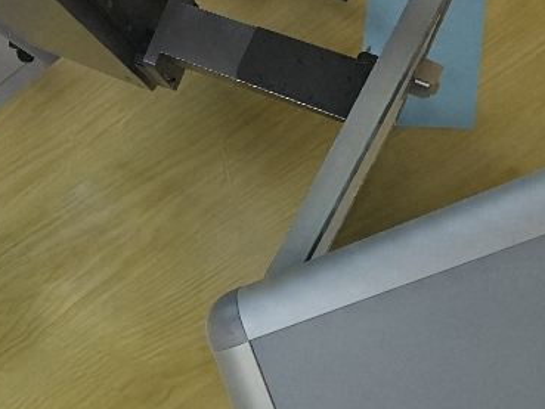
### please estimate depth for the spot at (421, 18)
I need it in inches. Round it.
5 inches

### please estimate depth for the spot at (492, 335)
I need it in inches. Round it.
4 inches

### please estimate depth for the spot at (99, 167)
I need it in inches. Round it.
17 inches

